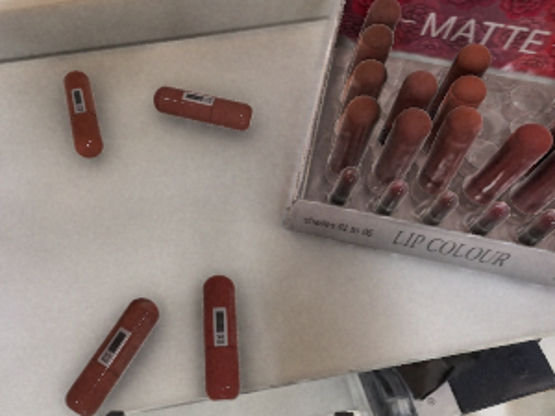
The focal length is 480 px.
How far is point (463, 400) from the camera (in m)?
0.687
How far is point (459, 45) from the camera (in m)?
0.365
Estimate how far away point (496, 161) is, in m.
0.301
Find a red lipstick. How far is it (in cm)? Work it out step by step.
Location: (481, 182)
Edge pixels: (469, 197), (545, 127)
Size in the image = sqrt((545 - 469)**2 + (197 - 127)**2) = 103 px
Actual size ~ 6.5 cm
Depth = focal length * actual size / size in the image = 480 * 6.5 / 103 = 30.3 cm
